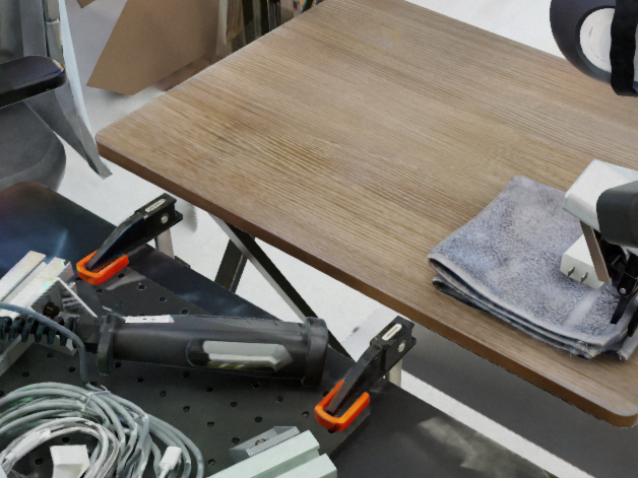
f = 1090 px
**How far does the camera sit from point column 463, row 121? Tell me briefly.**
The camera sees point column 463, row 121 at a depth of 115.1 cm.

**How far does the camera sit from point column 19, row 26? Tell me briefly.**
The camera sees point column 19, row 26 at a depth of 156.8 cm.

**How far does the camera sit from point column 332, row 154? Tell me briefly.**
The camera sees point column 332, row 154 at a depth of 110.9 cm.

**How far does the camera sit from point column 36, row 199? Tell me briefly.**
The camera sees point column 36, row 199 at a depth of 105.2 cm.

**How far does the camera sit from point column 212, row 106? Tell me briefly.**
The camera sees point column 212, row 106 at a depth of 118.4 cm.

